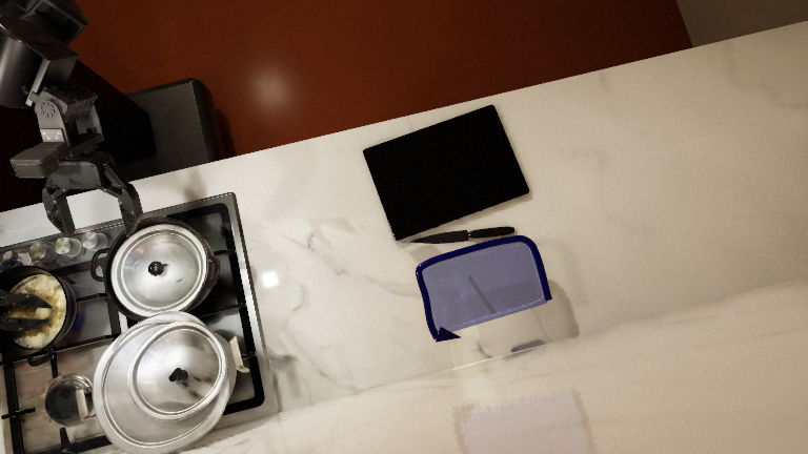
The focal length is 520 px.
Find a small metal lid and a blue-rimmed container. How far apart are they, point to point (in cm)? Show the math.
Small metal lid: at (162, 368), depth: about 93.0 cm
Blue-rimmed container: at (495, 287), depth: about 108.3 cm
Difference across the image: about 64.0 cm
Depth difference = 108.3 - 93.0 = 15.3 cm
Distance = sqrt(difference across the image^2 + depth difference^2) = sqrt(64.0^2 + 15.3^2) = 65.8 cm
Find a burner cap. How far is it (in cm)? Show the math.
Pixel: (62, 398)
Edge pixels: (59, 384), (63, 420)
Size in pixels = sqrt((63 - 59)^2 + (420 - 384)^2) = 36 px
Real size: about 7.4 cm
Depth = focal length * real size / size in pixels = 520 * 7.4 / 36 = 106.9 cm
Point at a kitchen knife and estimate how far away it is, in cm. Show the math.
Pixel: (453, 239)
Edge pixels: (409, 241), (514, 230)
Size in pixels = sqrt((514 - 409)^2 + (241 - 230)^2) = 106 px
Real size: about 23.8 cm
Depth = focal length * real size / size in pixels = 520 * 23.8 / 106 = 116.8 cm
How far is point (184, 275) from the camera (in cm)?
105.4
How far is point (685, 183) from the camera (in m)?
1.193
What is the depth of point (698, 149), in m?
1.206
